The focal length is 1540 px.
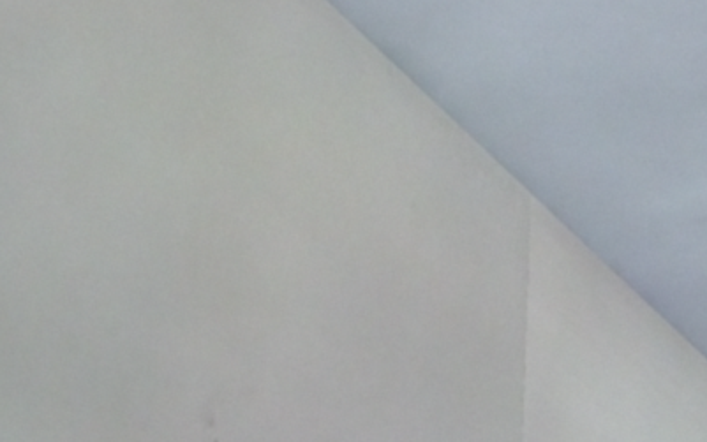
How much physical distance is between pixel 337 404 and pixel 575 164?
0.240 metres

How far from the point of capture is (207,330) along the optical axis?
59.3 cm

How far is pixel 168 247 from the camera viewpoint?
581 millimetres

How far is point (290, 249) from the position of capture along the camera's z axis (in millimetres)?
651

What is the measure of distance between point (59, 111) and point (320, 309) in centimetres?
17.1

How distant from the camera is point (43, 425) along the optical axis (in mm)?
507

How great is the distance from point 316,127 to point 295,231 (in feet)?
0.180

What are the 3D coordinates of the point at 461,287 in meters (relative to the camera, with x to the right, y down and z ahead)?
(0.054, 0.034, 0.778)

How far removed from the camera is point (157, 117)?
588 millimetres

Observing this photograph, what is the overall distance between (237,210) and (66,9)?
11.6 centimetres

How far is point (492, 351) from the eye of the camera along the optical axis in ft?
2.613

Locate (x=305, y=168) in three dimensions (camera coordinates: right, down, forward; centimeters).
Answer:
(-2.1, -2.3, 67.3)

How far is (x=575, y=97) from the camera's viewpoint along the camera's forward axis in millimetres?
775

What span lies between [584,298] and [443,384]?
7.42 inches

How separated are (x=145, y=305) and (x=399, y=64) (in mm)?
243

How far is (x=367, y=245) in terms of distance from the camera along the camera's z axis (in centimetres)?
70.7

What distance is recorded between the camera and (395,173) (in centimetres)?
74.0

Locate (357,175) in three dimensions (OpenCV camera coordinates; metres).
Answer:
(0.002, -0.021, 0.709)
